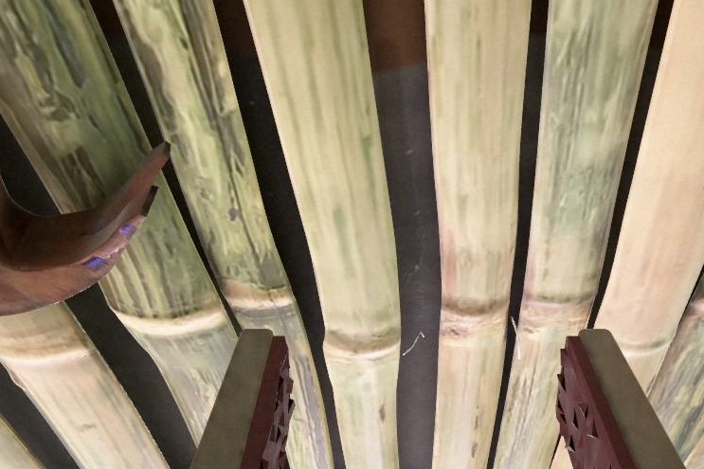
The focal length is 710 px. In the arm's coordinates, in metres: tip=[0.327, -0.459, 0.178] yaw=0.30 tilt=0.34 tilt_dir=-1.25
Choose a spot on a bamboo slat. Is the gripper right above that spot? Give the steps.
Bamboo slat: pixel (315, 31)
Spot straight below the gripper: (406, 34)
Gap right in the image ≈ -0.023 m
Gap up in the image ≈ 0.018 m
Image right, in the arm's axes = (cos(yaw), sin(yaw)) = (cos(0.30), sin(0.30)) = (0.955, 0.296)
Image up, in the arm's axes = (-sin(yaw), cos(yaw)) = (-0.296, 0.955)
Move = gap right × image right + gap up × image up = -0.023 × (0.955, 0.296) + 0.018 × (-0.296, 0.955) = (-0.027, 0.010) m
New position = tip + move = (0.327, -0.459) + (-0.027, 0.010) = (0.300, -0.449) m
Length of the move = √((-0.027)² + 0.010²) = 0.029 m
Lined up (within 0.02 m)? 0.029 ≥ 0.02, so no
